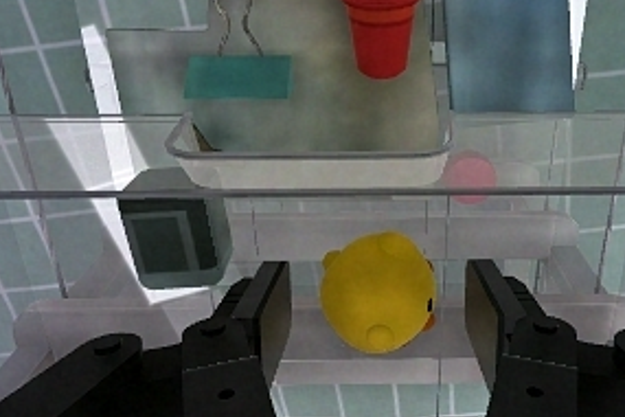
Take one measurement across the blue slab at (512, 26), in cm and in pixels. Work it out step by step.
Physical size ~ 4.6 cm
Opposite edges: (443, 30), (569, 23)
Size in the image = sqrt((569 - 443)**2 + (30 - 23)**2) = 126 px
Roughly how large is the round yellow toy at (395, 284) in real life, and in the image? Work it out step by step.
Physical size ~ 3.4 cm
Opposite edges: (327, 317), (433, 267)
Size in the image = sqrt((433 - 327)**2 + (317 - 267)**2) = 117 px
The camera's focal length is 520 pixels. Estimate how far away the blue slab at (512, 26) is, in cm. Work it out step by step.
Depth = focal length * physical size / size in the image = 520 * 4.6 / 126 = 19.0 cm
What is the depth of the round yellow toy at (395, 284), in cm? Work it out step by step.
Depth = focal length * physical size / size in the image = 520 * 3.4 / 117 = 15.1 cm
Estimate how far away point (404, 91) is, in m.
0.206
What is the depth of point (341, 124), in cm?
21.1
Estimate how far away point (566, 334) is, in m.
0.105
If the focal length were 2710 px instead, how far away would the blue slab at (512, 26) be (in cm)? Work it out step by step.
Depth = focal length * physical size / size in the image = 2710 * 4.6 / 126 = 98.9 cm
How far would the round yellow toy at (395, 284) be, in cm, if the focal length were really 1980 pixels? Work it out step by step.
Depth = focal length * physical size / size in the image = 1980 * 3.4 / 117 = 57.5 cm
